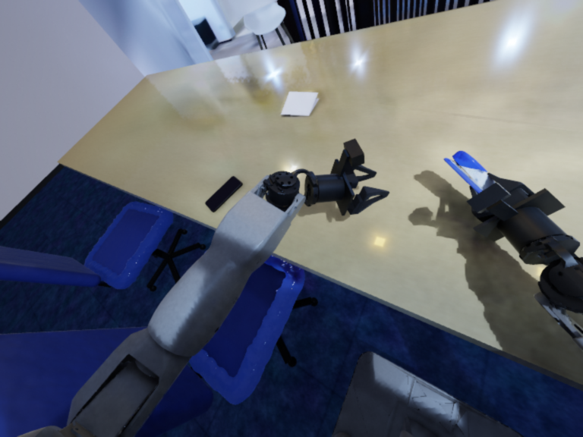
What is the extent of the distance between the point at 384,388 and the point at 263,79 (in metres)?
1.525

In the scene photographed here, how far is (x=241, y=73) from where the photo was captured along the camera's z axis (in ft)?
4.586

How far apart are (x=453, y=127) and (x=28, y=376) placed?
1218 mm

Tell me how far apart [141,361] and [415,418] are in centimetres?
86.8

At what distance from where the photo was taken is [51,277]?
1045mm

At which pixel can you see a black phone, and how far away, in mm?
[215,202], 836 mm

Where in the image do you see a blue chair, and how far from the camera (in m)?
(121, 246), 1.449 m

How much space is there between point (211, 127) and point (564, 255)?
129.5 centimetres

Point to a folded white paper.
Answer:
(299, 107)

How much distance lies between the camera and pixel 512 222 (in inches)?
13.55

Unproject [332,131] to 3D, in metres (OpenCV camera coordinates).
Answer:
(0.150, -0.314, 0.805)

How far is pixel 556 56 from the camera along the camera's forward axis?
618mm

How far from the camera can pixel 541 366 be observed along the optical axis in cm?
34.9

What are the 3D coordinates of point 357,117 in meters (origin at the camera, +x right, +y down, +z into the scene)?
(0.237, -0.361, 0.794)

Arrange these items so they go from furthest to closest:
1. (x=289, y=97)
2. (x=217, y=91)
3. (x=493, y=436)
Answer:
(x=217, y=91)
(x=289, y=97)
(x=493, y=436)

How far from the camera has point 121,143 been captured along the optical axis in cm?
156.8

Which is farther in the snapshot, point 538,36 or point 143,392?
point 538,36

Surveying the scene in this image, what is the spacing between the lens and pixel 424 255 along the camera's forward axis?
0.490 metres

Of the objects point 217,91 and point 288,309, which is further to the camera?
point 217,91

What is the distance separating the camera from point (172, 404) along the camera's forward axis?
1.932ft
